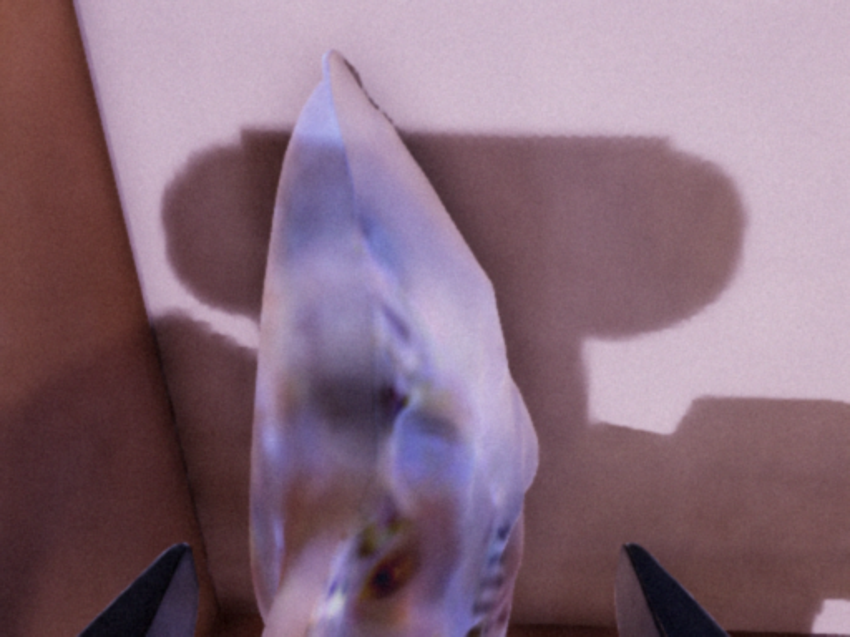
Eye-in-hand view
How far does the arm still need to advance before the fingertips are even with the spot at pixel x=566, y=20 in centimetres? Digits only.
3.9
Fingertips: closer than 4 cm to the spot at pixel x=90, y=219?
no
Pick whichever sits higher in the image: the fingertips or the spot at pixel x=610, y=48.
the spot at pixel x=610, y=48
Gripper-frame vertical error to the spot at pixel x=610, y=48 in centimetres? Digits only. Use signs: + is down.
-5.6
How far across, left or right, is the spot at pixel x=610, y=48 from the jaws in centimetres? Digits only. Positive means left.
-2.6
